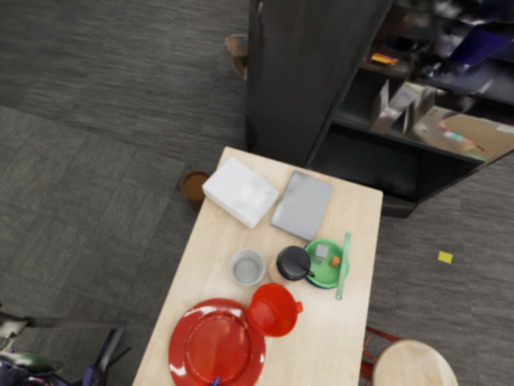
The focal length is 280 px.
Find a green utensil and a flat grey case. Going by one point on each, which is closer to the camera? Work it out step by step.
Green utensil: pixel (340, 280), depth ≈ 82.1 cm
Flat grey case: pixel (288, 216), depth ≈ 92.9 cm
Compare the depths: 82.1 < 92.9
Closer to the camera: green utensil
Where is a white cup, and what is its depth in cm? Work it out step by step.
Location: (249, 269)
Opposite edges: (229, 266), (264, 266)
Apparent span = 264 − 229 = 35 px
Actual span ≈ 10.1 cm
Distance from the camera = focal length × actual span / apparent span = 280 × 10.1 / 35 = 80.8 cm
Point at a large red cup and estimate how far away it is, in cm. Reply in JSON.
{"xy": [271, 302], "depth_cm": 84.7}
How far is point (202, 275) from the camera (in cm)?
86.8
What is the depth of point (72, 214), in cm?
186.9
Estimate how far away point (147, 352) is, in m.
0.784
